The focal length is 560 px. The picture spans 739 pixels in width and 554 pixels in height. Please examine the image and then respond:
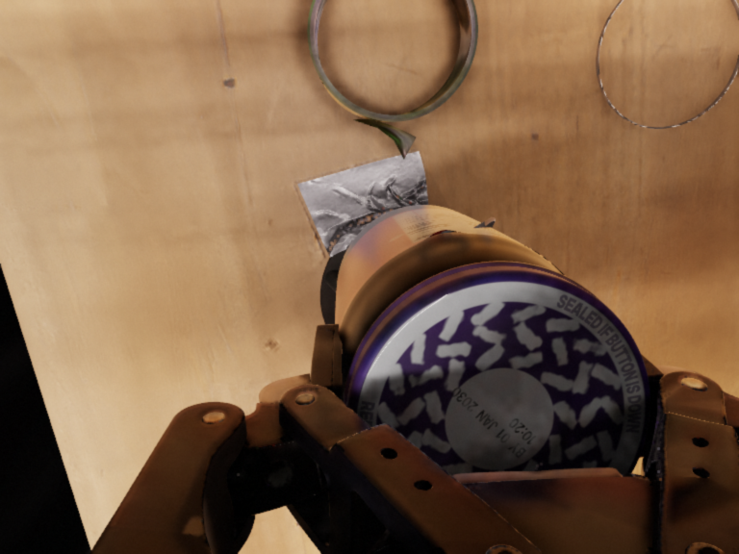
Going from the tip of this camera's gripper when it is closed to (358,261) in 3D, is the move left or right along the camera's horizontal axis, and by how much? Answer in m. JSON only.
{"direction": "left", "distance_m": 0.029}

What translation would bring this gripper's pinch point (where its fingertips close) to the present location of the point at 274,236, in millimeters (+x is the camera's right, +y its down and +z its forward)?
(-80, -43, 156)

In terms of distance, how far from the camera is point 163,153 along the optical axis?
1.021ft

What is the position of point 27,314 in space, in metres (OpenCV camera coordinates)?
(-0.205, 0.023, 0.338)

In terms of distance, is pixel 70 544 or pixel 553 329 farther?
pixel 70 544

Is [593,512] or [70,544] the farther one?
[70,544]

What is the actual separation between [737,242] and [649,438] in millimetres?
263

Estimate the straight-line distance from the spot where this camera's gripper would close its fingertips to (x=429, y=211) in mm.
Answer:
54

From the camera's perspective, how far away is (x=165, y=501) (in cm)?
8.9

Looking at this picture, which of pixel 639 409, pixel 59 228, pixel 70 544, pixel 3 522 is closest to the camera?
pixel 639 409

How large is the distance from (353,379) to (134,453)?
31.0 cm

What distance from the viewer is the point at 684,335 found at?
357 millimetres

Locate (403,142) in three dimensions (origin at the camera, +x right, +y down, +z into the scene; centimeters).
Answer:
(1.8, -7.1, 29.8)

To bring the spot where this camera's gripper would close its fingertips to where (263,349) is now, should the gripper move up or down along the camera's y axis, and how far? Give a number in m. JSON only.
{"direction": "down", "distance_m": 0.026}

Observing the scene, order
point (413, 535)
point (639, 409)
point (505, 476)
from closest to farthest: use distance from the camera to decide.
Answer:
point (413, 535) < point (505, 476) < point (639, 409)

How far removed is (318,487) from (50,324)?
28.7cm

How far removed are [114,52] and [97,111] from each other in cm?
3.2

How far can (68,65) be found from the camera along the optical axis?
0.30 m

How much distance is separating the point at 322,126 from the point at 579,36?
14.5 centimetres

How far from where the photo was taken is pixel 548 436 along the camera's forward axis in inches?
4.85

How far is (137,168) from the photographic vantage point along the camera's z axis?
0.31m

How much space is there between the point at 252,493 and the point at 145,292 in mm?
250

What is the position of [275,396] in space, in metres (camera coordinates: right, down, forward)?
(-0.021, 0.027, 0.129)

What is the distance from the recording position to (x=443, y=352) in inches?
4.61

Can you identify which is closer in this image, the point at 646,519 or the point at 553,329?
the point at 646,519

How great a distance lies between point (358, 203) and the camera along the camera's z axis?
32.3cm

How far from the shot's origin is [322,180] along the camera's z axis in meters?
0.32
